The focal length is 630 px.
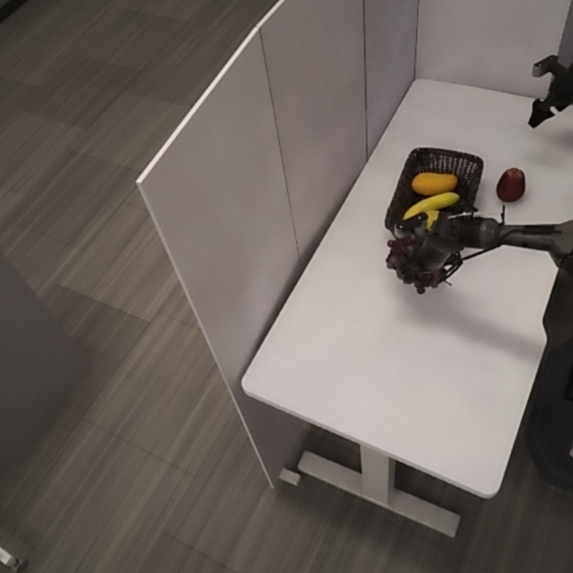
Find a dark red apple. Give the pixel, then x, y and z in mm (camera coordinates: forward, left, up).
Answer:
[510, 192], at (1602, -566, 237)

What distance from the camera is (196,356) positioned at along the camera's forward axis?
2359 millimetres

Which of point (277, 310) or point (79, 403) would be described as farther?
point (79, 403)

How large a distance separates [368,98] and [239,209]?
634mm

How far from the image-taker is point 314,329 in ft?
4.894

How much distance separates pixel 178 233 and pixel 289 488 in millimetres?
1258

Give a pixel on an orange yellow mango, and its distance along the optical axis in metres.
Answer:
(437, 185), 1.634 metres

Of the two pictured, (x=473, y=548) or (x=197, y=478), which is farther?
(x=197, y=478)

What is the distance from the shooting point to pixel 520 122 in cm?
180.9

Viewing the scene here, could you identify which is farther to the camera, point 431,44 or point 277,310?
point 431,44

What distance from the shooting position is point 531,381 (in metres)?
1.350

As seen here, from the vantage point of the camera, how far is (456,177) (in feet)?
5.632

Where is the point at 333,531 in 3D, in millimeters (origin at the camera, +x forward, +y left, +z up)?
(1934, -144, -757)

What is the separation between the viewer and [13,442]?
2.155 m

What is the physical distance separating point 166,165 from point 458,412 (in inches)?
31.65

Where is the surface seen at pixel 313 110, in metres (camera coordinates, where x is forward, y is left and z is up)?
(1.383, -0.060, 0.387)

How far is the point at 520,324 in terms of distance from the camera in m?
1.433

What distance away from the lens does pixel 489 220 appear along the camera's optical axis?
110.4 centimetres

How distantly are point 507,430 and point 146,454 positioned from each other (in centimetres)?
130.5
